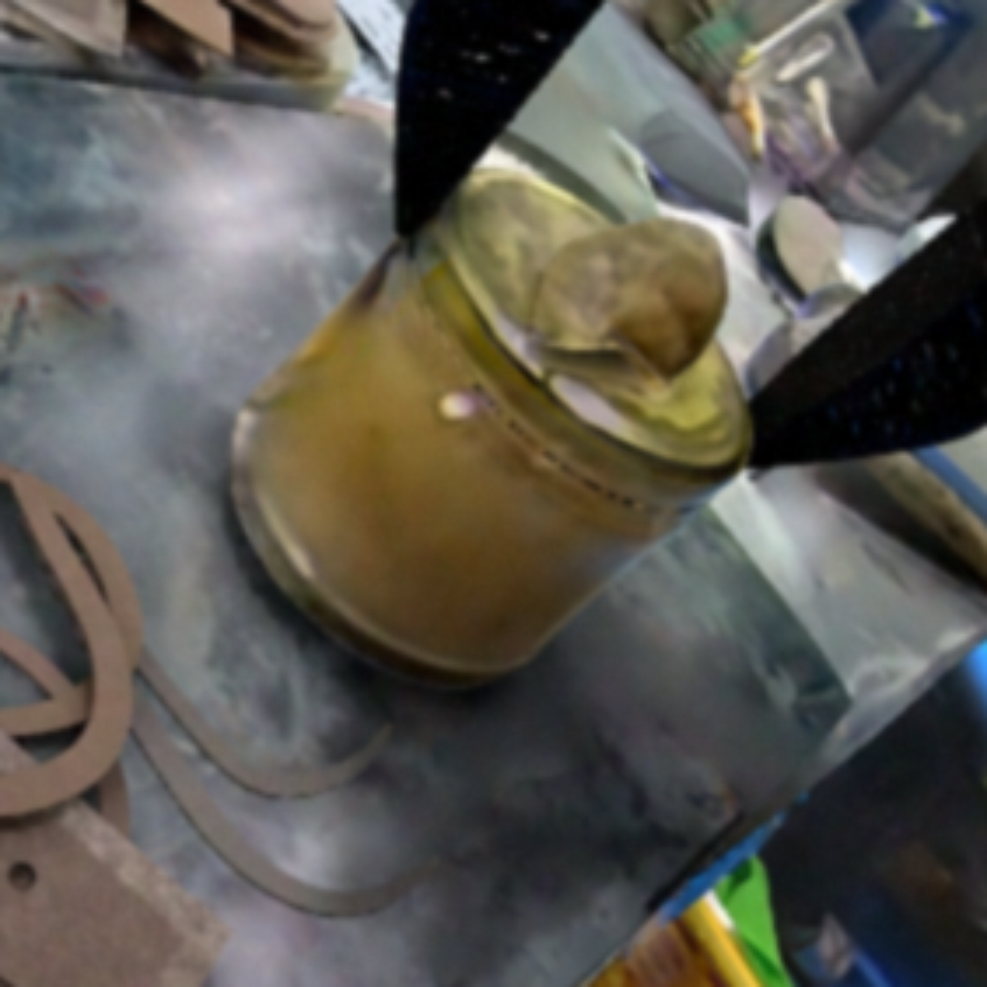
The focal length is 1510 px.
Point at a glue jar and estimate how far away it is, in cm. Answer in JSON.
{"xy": [453, 495], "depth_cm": 28.7}
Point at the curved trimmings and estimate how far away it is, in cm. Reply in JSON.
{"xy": [99, 614], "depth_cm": 27.1}
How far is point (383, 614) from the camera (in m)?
0.305
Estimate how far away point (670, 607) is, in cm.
40.9
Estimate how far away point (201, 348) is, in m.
0.356
